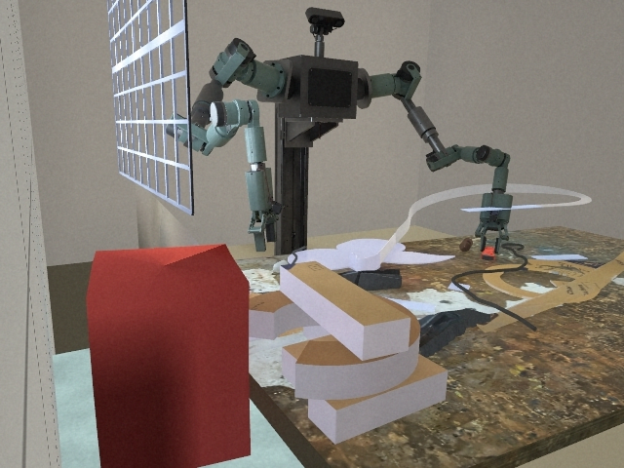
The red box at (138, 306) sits 0.6 m from the camera.
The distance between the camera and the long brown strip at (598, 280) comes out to 1.3 m.
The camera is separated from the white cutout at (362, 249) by 1.6 m.
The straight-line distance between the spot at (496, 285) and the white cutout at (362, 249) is 0.5 m.
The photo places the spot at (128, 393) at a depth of 0.6 m.
